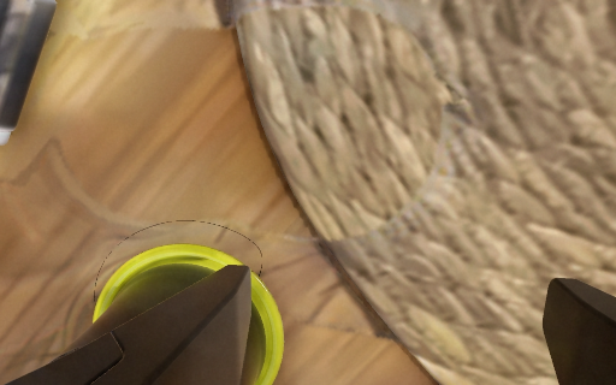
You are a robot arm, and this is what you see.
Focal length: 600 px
### How far apart are the surface at (75, 236) and the surface at (42, 330) in real space, point to point? A rough figure will do.
0.04 m

### Find the depth of the surface at (175, 296). A rough figure will do.
0.09 m

### Along the viewing direction, how far away is the surface at (337, 234)? A rough figure will do.
0.19 m

### The surface at (615, 348) is less than 0.2 m from camera, true? (Y/N)
Y

### Need depth of the surface at (75, 236) from the camera. A rough figure will do.
0.20 m

### How far away from the viewer does the surface at (313, 143) sit? A rough figure will do.
0.19 m

### Could you tell me how far apart the surface at (175, 296) and the surface at (313, 143) really are? A rough figure will do.
0.10 m

